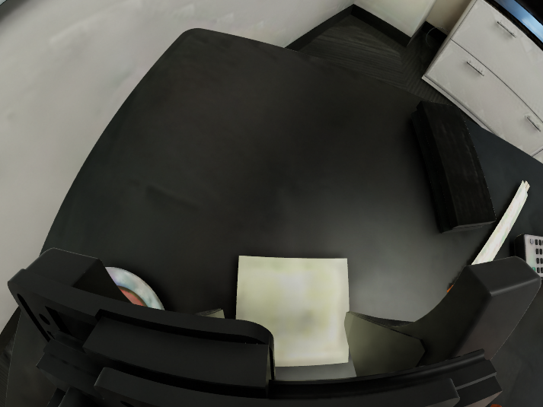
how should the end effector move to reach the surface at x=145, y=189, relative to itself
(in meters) left: 0.114; up: 0.049; forward: 0.074
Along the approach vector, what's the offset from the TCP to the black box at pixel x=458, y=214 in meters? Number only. 0.064
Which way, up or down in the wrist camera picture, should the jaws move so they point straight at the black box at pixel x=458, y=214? up
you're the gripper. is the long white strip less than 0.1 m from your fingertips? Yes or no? No.
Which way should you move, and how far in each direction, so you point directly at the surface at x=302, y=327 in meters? right: 0.012; down: 0.024
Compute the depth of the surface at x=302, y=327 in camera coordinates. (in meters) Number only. 0.159
